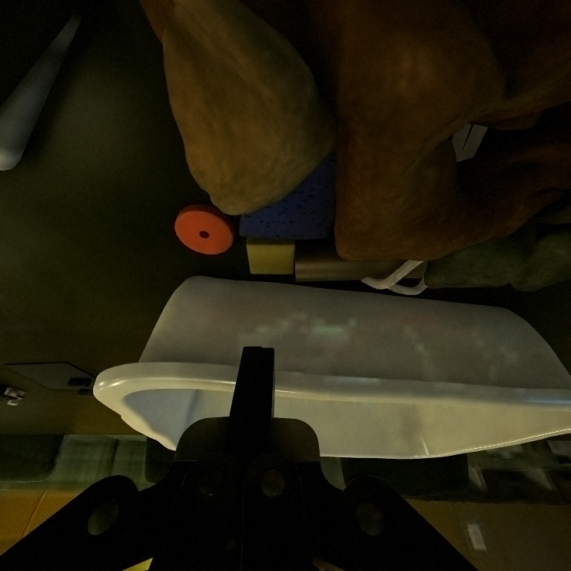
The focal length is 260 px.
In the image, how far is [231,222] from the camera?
175 mm

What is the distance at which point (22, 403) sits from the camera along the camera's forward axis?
22.22 inches

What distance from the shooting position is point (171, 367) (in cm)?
14.0

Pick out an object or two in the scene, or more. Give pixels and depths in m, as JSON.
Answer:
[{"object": "orange disc", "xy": [206, 220], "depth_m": 0.166}, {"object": "white cord", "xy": [380, 282], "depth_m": 0.173}, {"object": "yellow block", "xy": [283, 260], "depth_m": 0.182}]

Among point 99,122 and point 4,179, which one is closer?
point 99,122

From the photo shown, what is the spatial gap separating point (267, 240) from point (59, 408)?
2.447 feet

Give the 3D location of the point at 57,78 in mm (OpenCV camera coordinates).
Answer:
(-105, -95, 116)

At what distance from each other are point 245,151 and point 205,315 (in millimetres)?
131

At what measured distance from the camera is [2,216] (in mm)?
175

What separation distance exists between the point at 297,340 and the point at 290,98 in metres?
0.143

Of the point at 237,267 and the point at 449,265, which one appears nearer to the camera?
the point at 449,265

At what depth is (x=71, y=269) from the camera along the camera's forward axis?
21.7 cm

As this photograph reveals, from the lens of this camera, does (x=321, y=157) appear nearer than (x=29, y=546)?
No

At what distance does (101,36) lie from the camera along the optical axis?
0.345ft

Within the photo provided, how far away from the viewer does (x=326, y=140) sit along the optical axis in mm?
76

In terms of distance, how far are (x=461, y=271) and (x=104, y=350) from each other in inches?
16.29

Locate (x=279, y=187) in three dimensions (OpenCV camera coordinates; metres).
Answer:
(-0.002, -0.030, 0.078)

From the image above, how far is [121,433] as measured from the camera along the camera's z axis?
0.854 metres
